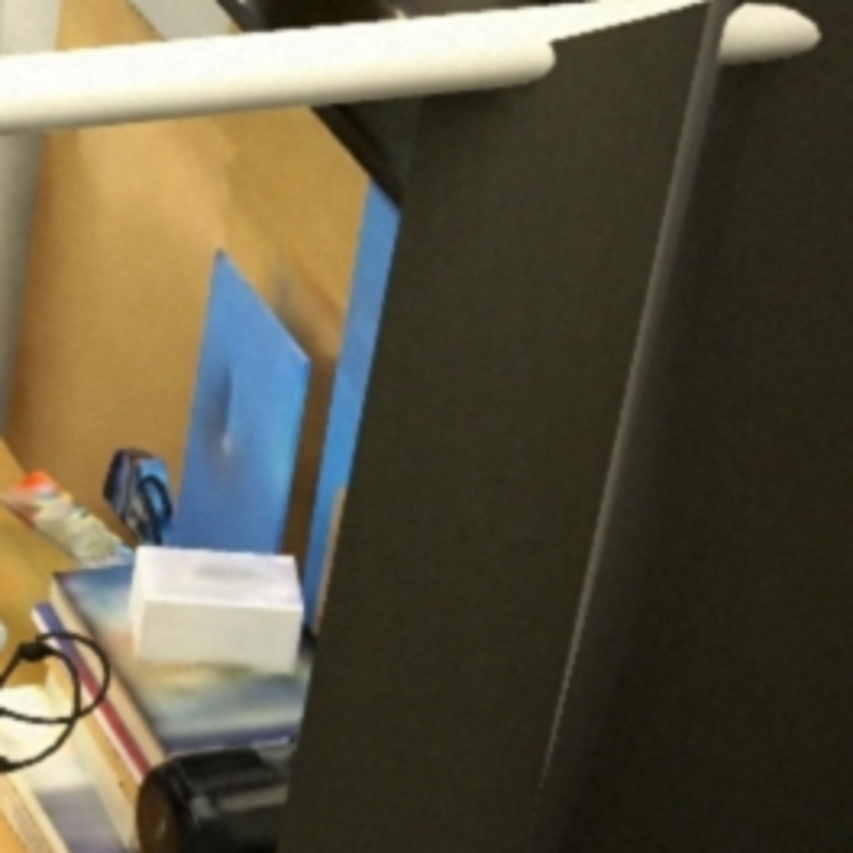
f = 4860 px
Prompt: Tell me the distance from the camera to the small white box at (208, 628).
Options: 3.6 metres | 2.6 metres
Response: 3.6 metres

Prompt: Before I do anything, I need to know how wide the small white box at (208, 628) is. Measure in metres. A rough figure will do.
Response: 0.1 metres

